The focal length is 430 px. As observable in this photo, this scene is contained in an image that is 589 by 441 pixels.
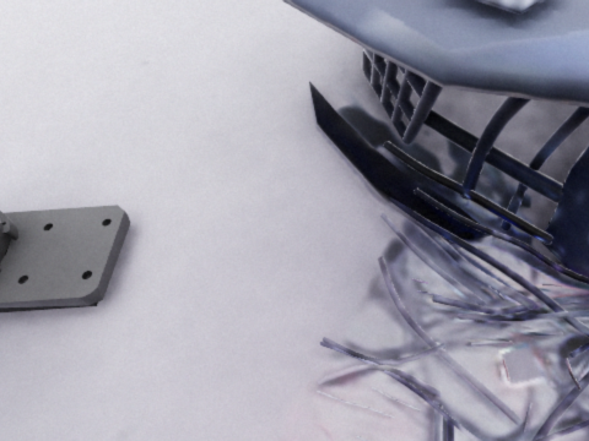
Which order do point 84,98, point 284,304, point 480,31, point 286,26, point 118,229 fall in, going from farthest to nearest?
1. point 286,26
2. point 84,98
3. point 118,229
4. point 284,304
5. point 480,31

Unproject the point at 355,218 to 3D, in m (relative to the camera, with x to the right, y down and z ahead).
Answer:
(0.041, -0.001, 0.285)

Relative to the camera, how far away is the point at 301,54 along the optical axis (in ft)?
1.37

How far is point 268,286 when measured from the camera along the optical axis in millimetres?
264

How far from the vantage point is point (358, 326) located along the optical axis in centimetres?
23.9

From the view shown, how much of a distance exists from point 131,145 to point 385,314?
253 millimetres

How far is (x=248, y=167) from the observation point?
0.33 m

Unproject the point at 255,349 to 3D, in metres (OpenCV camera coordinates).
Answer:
(-0.021, 0.071, 0.241)

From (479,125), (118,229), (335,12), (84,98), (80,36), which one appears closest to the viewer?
(335,12)

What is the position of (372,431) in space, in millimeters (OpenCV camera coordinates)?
(37, 101, 205)

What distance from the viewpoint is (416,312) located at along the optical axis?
238 mm

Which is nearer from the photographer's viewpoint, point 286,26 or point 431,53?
point 431,53

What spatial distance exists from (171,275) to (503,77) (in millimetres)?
217

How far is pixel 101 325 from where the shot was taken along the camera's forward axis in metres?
0.27

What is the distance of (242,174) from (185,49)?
0.664 feet

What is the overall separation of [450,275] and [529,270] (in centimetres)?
4.5

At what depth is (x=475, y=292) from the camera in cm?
24.0

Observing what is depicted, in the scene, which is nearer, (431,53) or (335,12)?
(431,53)

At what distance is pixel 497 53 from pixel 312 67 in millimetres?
250

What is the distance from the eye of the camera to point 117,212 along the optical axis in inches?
11.75

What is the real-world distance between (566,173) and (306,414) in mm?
229

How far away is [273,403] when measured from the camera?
0.726 ft

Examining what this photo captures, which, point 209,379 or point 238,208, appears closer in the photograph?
point 209,379
